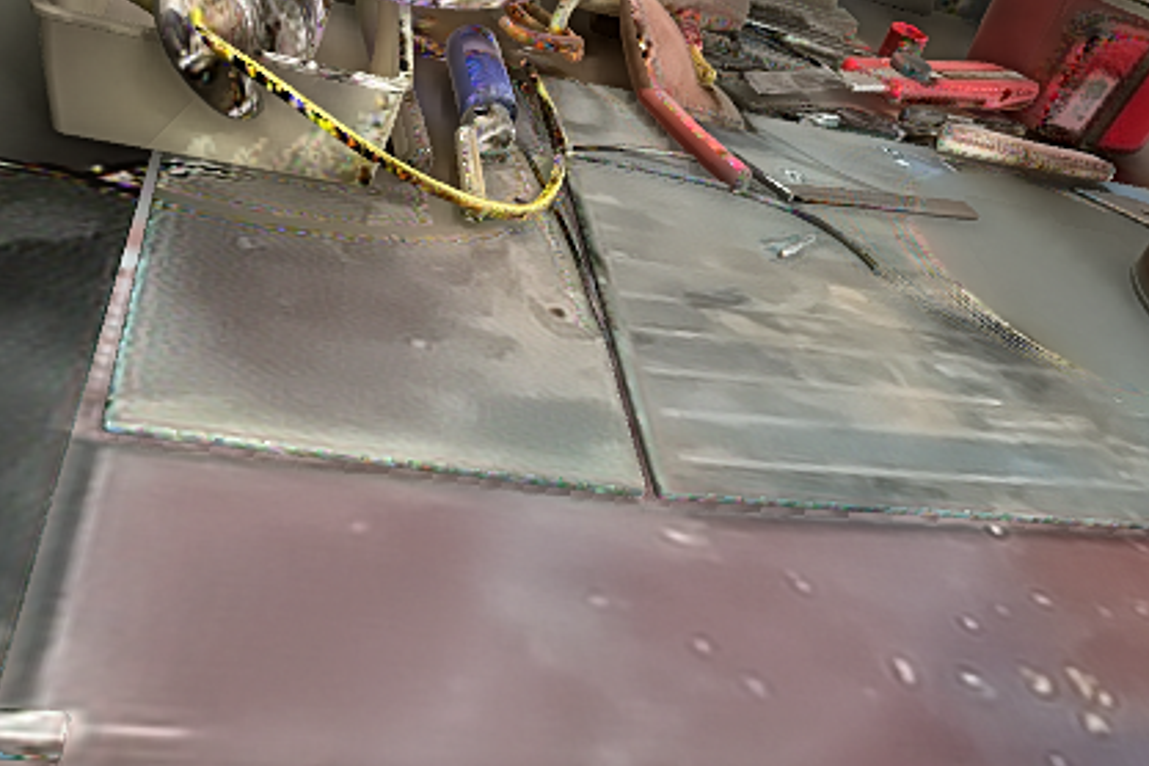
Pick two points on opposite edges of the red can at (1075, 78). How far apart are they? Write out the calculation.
Real span ~ 8.0 cm
Edges: (1044, 137), (1115, 5)
Span in the image = sqrt((1115 - 1044)**2 + (137 - 5)**2) = 150 px
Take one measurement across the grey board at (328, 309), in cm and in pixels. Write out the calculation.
Real span ~ 14.8 cm
Edges: (132, 286), (605, 343)
Span in the image = sqrt((605 - 132)**2 + (343 - 286)**2) = 476 px
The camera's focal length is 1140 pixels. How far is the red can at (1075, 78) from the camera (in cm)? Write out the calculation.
Depth = focal length * real span / span in the image = 1140 * 8.0 / 150 = 60.8 cm
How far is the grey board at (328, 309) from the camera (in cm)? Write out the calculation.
Depth = focal length * real span / span in the image = 1140 * 14.8 / 476 = 35.4 cm
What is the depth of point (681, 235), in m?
0.453
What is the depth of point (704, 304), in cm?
41.9
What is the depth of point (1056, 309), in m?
0.498
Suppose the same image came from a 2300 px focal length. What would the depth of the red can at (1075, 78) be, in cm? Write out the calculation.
Depth = focal length * real span / span in the image = 2300 * 8.0 / 150 = 122.7 cm
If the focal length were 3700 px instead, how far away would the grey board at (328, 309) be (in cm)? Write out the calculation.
Depth = focal length * real span / span in the image = 3700 * 14.8 / 476 = 115.0 cm
